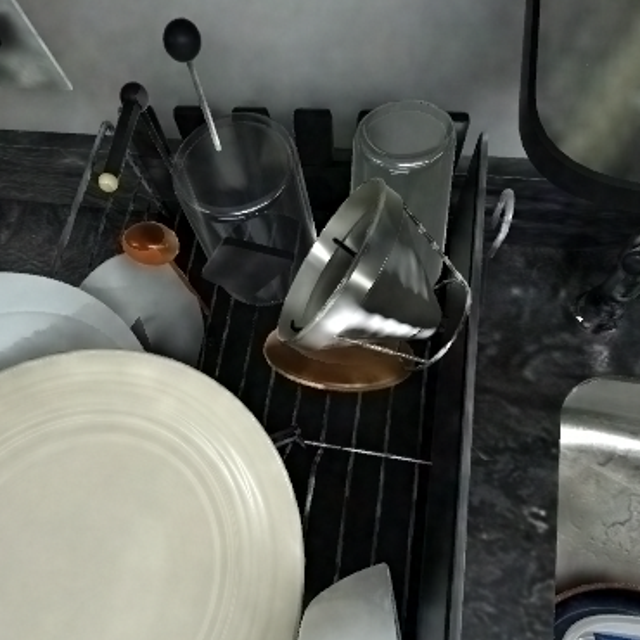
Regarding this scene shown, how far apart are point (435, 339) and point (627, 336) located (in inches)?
6.60

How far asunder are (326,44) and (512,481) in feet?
1.180

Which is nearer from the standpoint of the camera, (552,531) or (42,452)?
(42,452)

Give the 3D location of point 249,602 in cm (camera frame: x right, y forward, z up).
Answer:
(-4.3, 27.6, -16.8)

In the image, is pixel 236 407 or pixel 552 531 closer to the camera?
pixel 236 407

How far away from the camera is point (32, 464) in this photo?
0.217 meters

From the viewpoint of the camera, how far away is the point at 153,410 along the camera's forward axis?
26.4cm

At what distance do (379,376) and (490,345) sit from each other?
0.191 metres

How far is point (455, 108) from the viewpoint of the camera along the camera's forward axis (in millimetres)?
370

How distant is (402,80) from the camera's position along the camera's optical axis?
35.3cm

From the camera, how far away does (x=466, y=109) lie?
1.216 ft

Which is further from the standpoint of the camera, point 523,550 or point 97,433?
point 523,550

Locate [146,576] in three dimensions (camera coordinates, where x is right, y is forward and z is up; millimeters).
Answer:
(-93, 241, -136)

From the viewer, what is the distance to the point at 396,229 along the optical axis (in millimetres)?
240

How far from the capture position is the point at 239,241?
270 millimetres

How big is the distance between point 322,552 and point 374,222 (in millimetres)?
281

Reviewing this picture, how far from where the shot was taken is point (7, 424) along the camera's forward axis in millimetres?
211
